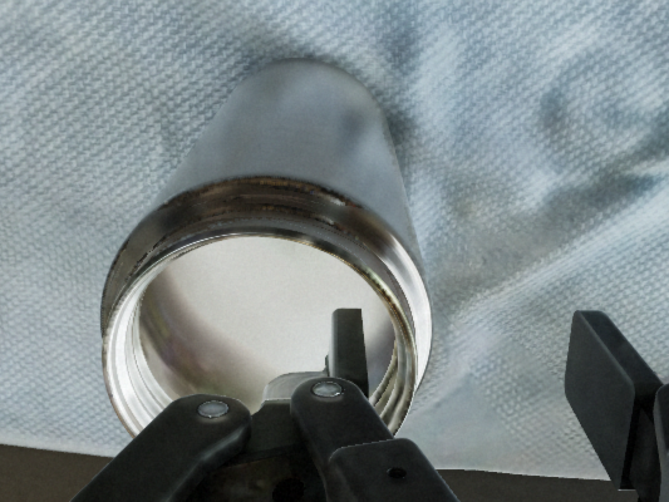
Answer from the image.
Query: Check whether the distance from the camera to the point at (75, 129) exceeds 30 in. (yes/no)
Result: no
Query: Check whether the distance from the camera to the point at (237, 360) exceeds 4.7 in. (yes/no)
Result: yes
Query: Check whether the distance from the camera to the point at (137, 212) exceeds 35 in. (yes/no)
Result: no
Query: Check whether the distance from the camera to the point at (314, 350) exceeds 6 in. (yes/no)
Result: yes
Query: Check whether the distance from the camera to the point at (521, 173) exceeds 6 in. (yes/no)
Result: yes
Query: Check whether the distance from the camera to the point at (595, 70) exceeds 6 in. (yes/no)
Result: yes
